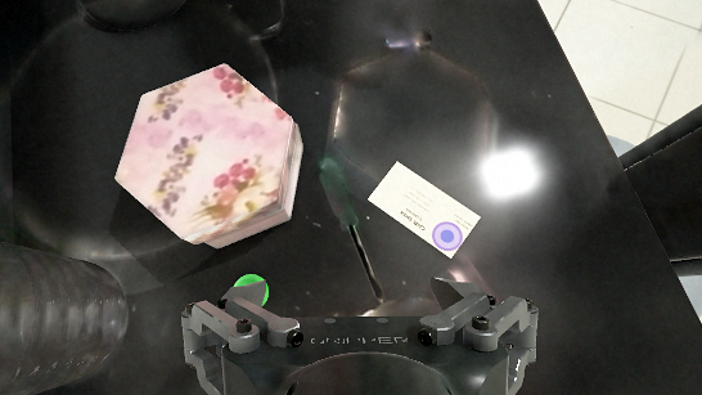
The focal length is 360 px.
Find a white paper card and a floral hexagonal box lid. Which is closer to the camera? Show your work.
White paper card: at (453, 228), depth ≈ 33.1 cm
Floral hexagonal box lid: at (184, 153), depth ≈ 29.4 cm
Comparison: 29.4 < 33.1
Answer: floral hexagonal box lid
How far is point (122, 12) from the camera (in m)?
0.407
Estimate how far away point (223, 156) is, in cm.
29.1
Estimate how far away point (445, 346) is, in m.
0.117
